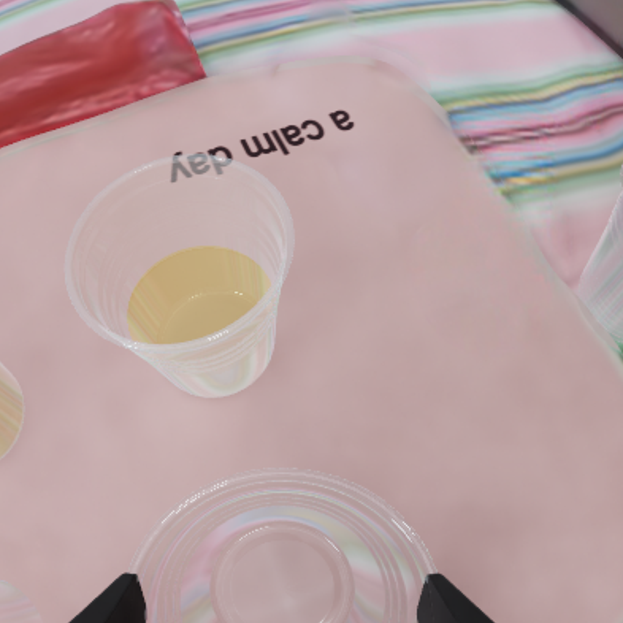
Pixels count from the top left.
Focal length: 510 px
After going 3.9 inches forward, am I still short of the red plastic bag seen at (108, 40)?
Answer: Yes
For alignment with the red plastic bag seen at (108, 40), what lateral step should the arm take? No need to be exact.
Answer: 11 centimetres left, approximately.
